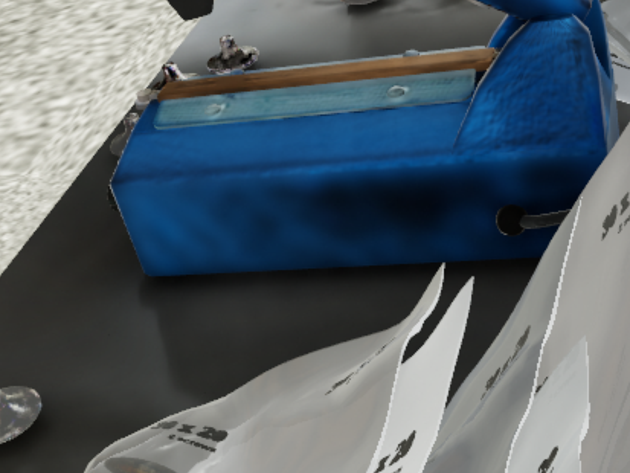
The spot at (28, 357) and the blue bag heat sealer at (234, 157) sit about 11.4 cm from each other.
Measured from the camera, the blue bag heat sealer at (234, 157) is 42.3 cm away.
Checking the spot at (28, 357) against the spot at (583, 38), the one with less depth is the spot at (583, 38).
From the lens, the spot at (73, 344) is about 44.3 cm away.
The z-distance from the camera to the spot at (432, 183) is 40.4 cm.
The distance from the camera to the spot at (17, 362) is 44.1 cm.
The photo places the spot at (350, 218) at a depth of 42.2 cm.
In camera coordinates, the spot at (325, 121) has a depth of 41.0 cm.
